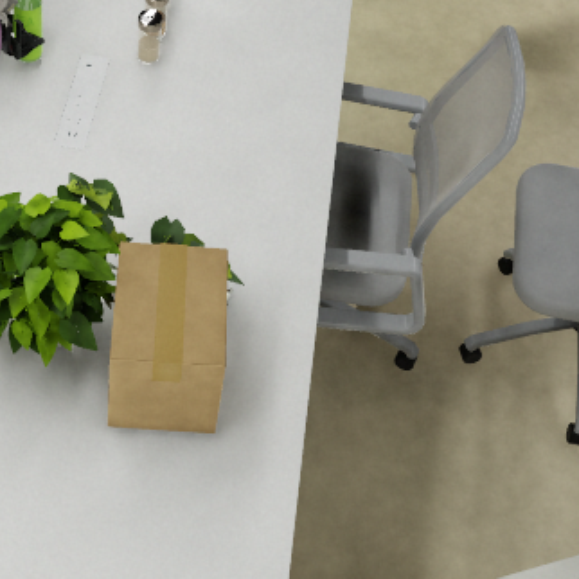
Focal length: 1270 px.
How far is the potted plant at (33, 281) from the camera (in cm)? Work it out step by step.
Physical span ≈ 29.0 cm
Edge pixels: (18, 348), (54, 196)
Span in the image = sqrt((54 - 18)^2 + (348 - 196)^2) = 156 px
Depth = focal length * physical span / span in the image = 1270 * 29.0 / 156 = 236.1 cm
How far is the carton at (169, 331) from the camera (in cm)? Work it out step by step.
Physical span ≈ 33.9 cm
Edge pixels: (163, 429), (175, 244)
Span in the image = sqrt((175 - 163)^2 + (429 - 244)^2) = 185 px
Depth = focal length * physical span / span in the image = 1270 * 33.9 / 185 = 232.7 cm
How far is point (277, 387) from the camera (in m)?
2.43
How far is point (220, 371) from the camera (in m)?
2.19
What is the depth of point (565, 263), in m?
3.04
